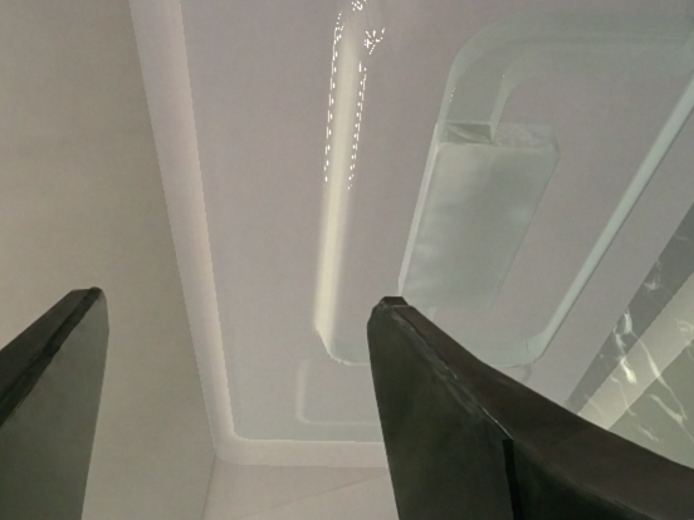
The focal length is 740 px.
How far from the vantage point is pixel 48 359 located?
102 mm

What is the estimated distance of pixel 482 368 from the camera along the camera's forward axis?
10.8 cm

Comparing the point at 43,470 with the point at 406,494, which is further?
the point at 406,494

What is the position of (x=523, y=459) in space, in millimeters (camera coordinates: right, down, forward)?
(19, 22, 84)

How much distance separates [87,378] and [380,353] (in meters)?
0.053

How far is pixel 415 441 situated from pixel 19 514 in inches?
2.37

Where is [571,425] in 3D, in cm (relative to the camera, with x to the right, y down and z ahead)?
(2.6, 1.9, 9.1)

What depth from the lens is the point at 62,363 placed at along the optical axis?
0.108m

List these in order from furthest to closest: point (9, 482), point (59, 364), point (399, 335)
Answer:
point (399, 335) → point (59, 364) → point (9, 482)

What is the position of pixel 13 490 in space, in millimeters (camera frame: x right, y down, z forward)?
(-40, 28, 87)

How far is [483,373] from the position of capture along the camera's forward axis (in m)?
0.106

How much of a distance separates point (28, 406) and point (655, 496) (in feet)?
0.232

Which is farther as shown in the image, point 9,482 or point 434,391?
point 434,391

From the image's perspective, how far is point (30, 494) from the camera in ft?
0.309

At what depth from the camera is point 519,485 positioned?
8.5 cm

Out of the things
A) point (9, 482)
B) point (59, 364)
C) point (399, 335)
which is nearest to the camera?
point (9, 482)

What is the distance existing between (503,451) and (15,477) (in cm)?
5.8

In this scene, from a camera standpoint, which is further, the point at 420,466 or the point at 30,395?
the point at 420,466

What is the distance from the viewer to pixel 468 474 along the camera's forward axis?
0.098m

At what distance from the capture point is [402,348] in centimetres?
12.5

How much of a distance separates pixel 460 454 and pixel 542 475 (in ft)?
0.072

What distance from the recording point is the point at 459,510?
10.2cm
